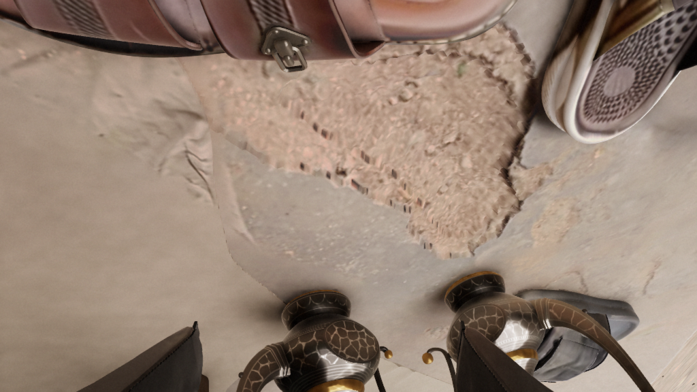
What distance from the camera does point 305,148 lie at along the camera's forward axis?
337 mm

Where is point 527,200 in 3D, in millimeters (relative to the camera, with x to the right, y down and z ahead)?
(172, 4, 431)

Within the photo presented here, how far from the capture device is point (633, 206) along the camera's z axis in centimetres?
48.1

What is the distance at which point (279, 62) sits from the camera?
204mm

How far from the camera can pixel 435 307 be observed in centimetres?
54.9

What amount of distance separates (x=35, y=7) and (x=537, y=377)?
2.104 ft

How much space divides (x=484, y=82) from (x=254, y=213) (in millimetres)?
206

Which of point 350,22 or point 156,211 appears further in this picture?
point 156,211

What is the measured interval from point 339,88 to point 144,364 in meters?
0.252

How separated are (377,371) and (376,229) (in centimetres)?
16.5

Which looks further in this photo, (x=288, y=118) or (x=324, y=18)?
(x=288, y=118)

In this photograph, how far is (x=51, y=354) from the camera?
1.444 feet

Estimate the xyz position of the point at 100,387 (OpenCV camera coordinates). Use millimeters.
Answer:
(-49, 38, 88)

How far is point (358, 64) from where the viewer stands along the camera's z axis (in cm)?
29.4

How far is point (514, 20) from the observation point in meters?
0.288

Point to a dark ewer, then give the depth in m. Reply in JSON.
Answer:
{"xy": [475, 290], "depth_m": 0.496}

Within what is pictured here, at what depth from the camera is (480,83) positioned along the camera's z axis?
13.21 inches

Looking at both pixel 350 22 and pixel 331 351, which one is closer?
pixel 350 22
